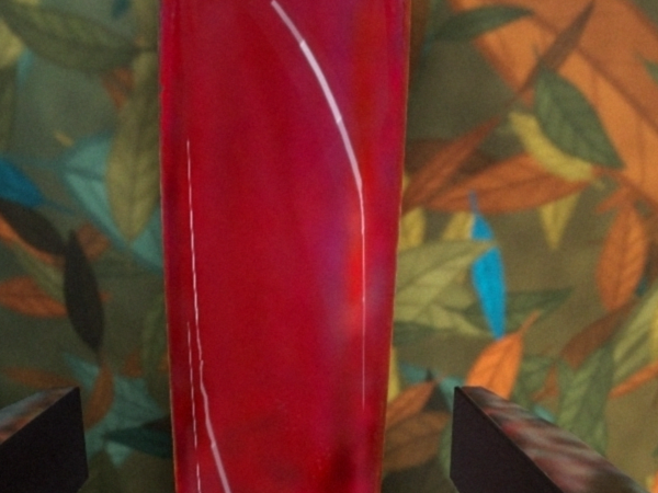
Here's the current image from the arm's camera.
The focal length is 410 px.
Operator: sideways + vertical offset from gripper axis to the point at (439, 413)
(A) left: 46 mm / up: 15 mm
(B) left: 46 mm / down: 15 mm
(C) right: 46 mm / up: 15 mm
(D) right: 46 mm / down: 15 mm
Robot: (D)
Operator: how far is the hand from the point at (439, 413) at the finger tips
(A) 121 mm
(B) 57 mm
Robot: (B)
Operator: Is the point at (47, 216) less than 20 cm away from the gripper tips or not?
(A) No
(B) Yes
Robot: (B)
